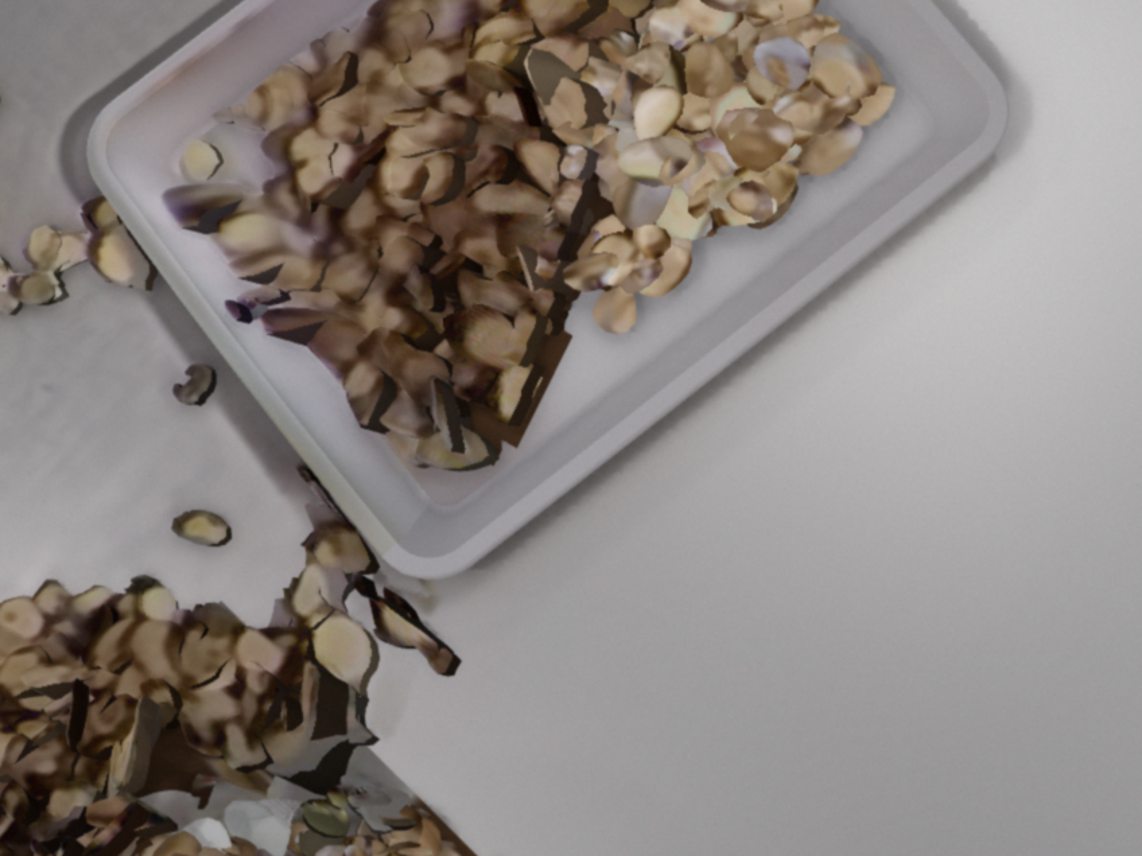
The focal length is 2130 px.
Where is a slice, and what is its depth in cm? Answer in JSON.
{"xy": [50, 683], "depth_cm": 72.6}
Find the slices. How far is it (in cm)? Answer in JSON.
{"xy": [453, 257], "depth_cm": 75.1}
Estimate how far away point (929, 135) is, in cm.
75.7
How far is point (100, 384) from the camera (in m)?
0.76
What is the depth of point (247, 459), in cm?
75.3
